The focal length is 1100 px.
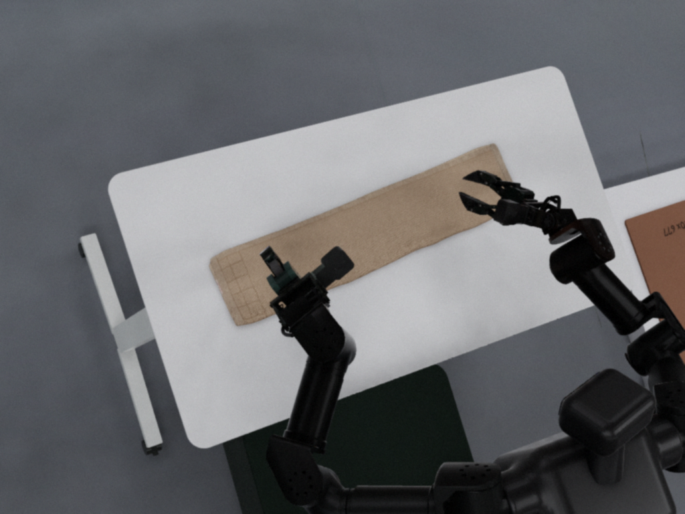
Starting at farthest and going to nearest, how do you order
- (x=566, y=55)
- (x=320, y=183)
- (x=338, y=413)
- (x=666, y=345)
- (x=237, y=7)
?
1. (x=566, y=55)
2. (x=237, y=7)
3. (x=338, y=413)
4. (x=320, y=183)
5. (x=666, y=345)

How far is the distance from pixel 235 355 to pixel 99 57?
4.047 ft

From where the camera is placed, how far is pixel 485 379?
3401 mm

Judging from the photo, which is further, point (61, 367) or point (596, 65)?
point (596, 65)

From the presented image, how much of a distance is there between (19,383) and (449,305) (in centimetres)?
117.9

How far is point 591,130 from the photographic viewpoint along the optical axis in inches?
146.75

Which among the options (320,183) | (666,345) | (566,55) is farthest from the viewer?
(566,55)

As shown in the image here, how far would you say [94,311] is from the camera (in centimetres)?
299.6

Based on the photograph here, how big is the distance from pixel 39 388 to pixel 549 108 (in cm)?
150.9

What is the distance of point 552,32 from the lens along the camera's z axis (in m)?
3.744

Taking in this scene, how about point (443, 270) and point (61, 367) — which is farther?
point (61, 367)

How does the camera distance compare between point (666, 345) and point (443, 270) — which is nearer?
point (666, 345)

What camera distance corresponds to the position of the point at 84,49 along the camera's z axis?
10.246ft

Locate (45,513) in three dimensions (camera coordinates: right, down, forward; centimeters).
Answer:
(-77.3, 66.7, 285.2)

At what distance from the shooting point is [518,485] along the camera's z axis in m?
1.865

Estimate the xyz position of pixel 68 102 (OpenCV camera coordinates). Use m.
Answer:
(-0.768, -0.433, 3.077)

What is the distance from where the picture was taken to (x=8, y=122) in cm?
300.5

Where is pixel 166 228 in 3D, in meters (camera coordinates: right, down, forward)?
(-0.367, -0.059, 2.290)

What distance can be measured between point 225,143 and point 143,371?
710 millimetres

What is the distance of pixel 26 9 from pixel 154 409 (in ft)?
3.859

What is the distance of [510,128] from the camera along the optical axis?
265.8 cm

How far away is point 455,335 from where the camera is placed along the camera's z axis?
8.208 feet

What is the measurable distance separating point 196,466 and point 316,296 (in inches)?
45.60
